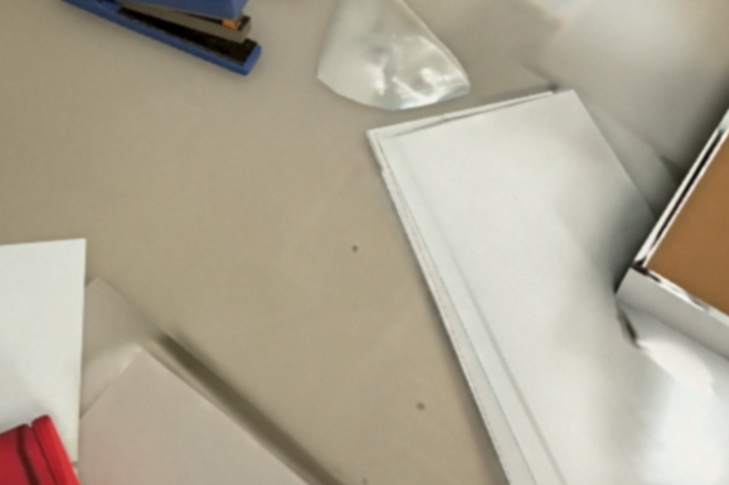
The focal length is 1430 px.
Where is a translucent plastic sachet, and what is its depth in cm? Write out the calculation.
Position in the image: (416, 69)
Endpoints: (327, 28), (470, 85)
Apparent span = √((470 − 327)² + (85 − 28)²) = 154 px
Actual span ≈ 8.6 cm
Distance from the camera = focal length × actual span / apparent span = 1430 × 8.6 / 154 = 79.9 cm
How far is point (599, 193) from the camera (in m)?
0.745
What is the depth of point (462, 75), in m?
0.789
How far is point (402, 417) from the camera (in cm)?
66.9
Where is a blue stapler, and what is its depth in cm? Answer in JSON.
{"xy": [174, 12], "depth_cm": 77.8}
